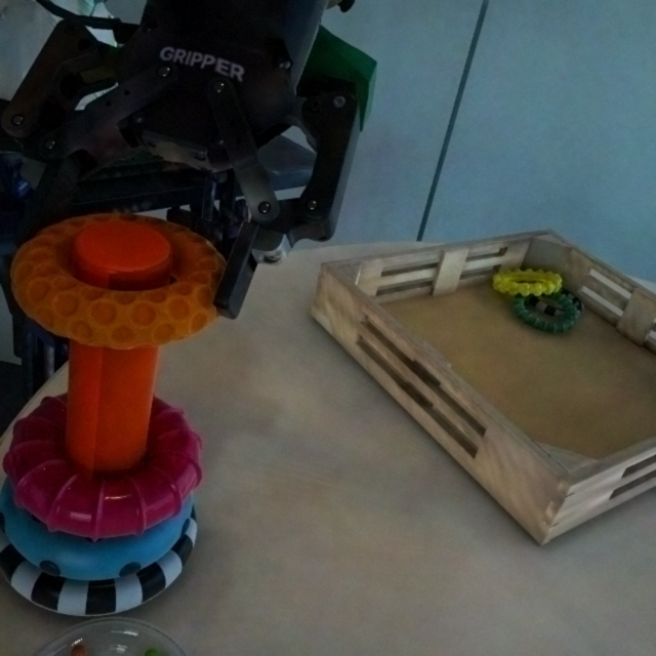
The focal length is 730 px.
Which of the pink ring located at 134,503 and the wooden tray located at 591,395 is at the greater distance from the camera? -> wooden tray
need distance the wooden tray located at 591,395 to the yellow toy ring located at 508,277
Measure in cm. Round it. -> 18
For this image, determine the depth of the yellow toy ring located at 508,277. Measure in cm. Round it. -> 76
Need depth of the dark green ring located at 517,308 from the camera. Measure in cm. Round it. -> 71
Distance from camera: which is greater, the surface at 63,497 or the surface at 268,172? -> surface at 268,172
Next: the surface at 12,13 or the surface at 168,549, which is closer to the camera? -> surface at 168,549
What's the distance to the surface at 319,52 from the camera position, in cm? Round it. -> 39
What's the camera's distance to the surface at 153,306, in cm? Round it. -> 28
